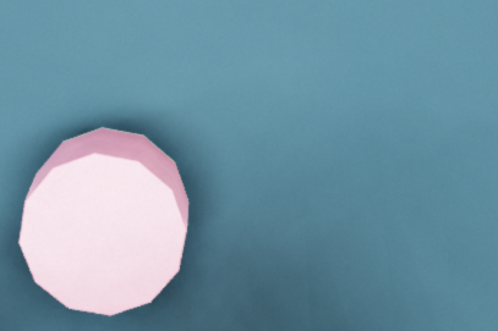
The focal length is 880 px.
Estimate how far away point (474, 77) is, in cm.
14.6
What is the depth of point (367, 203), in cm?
15.1
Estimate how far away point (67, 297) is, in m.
0.131
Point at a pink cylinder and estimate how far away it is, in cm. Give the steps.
Pixel: (74, 235)
Edge pixels: (24, 206), (185, 236)
Size in pixels = sqrt((185 - 24)**2 + (236 - 206)**2) = 164 px
True size ~ 2.4 cm
Depth = focal length * true size / size in pixels = 880 * 2.4 / 164 = 12.9 cm
